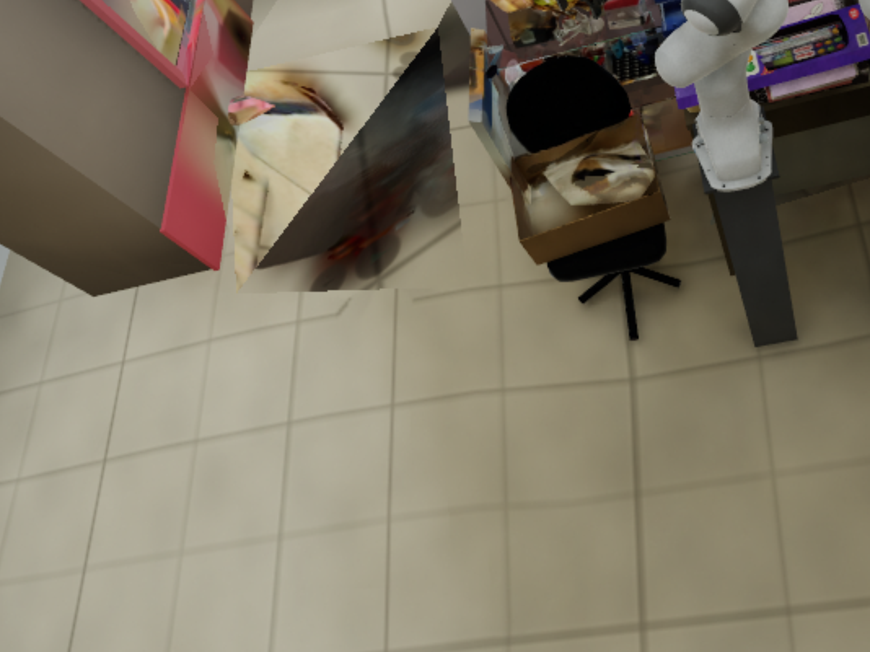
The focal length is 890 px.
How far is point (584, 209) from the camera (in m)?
2.86
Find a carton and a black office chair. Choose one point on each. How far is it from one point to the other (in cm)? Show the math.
Carton: at (554, 217), depth ≈ 288.4 cm
Black office chair: at (548, 113), depth ≈ 272.1 cm
Gap across the image ≈ 30.3 cm
Depth gap = 288.4 − 272.1 = 16.3 cm
Total distance = √(gap across the image² + depth gap²) = √(30.3² + 16.3²) = 34.4 cm
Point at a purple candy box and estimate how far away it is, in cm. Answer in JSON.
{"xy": [854, 51], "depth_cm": 214.9}
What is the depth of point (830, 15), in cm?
222.3
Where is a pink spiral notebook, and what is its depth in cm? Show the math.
Pixel: (810, 80)
Edge pixels: (770, 93), (855, 70)
Size in the image = √((855 − 770)² + (93 − 70)²) = 88 px
Actual size ≈ 20.4 cm
Distance from the camera = focal length × actual size ÷ size in the image = 890 × 20.4 ÷ 88 = 206.3 cm
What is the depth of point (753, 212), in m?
2.26
